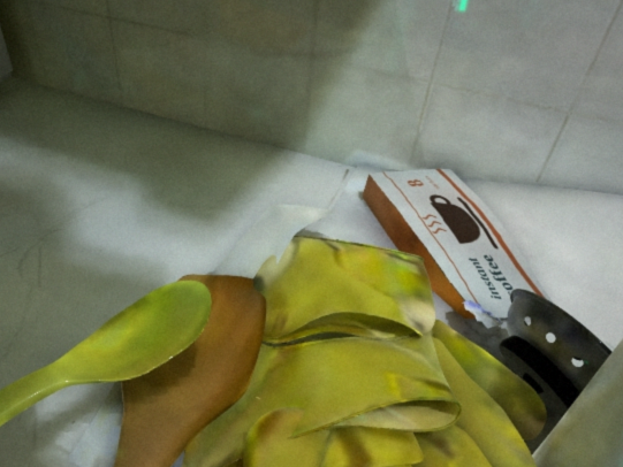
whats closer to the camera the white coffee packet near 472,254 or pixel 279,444 pixel 279,444
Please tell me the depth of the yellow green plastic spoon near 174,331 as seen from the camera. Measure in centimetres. 16.8 cm
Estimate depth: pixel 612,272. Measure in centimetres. 35.1 cm
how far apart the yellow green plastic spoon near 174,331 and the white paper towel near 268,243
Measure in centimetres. 13.6 cm
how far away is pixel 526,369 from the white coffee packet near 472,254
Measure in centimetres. 10.8 cm
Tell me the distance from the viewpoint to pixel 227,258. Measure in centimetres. 30.6 cm
